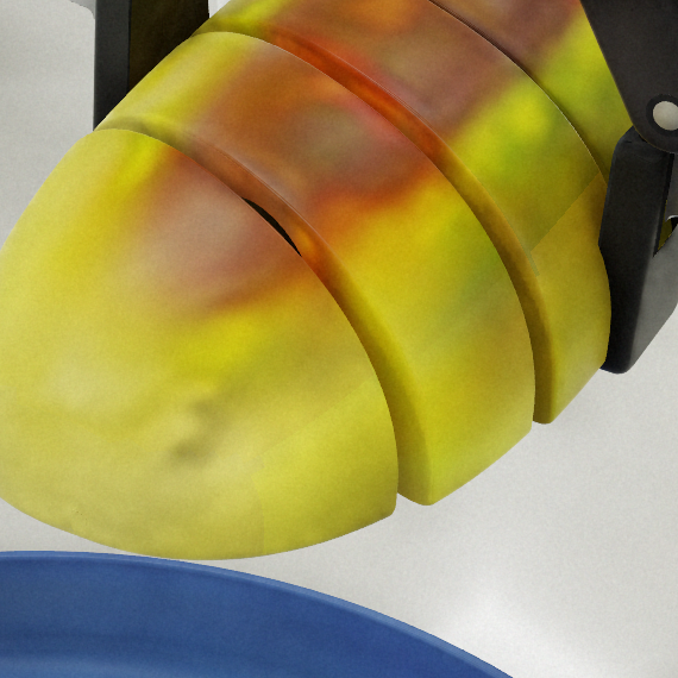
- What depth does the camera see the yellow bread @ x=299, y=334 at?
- Looks like 287 mm.
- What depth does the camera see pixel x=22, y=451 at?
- Looks like 289 mm.
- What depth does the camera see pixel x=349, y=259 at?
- Looks like 293 mm.
